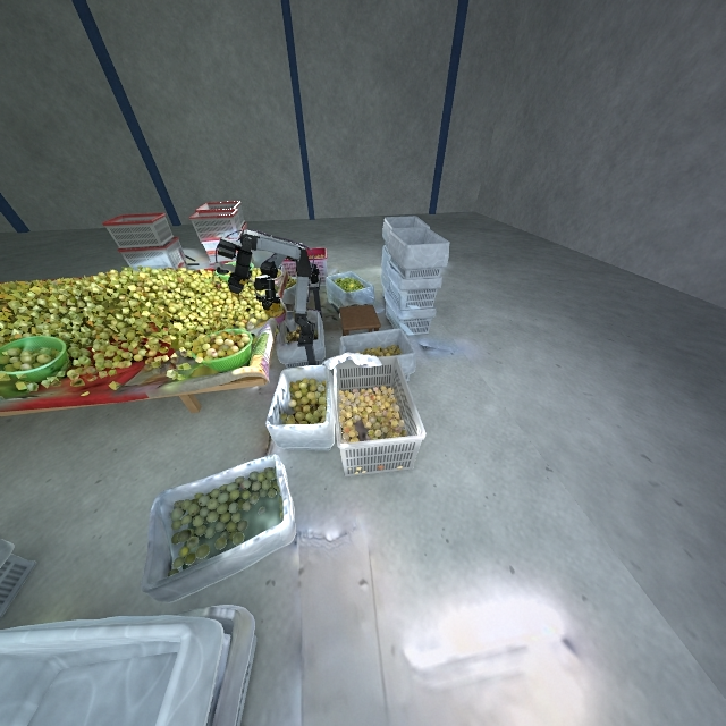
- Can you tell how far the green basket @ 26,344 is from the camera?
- 1.19 m.
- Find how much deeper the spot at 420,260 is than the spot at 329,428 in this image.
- 0.47 m.
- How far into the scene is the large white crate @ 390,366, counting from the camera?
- 1.42 m.
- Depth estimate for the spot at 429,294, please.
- 1.84 m.
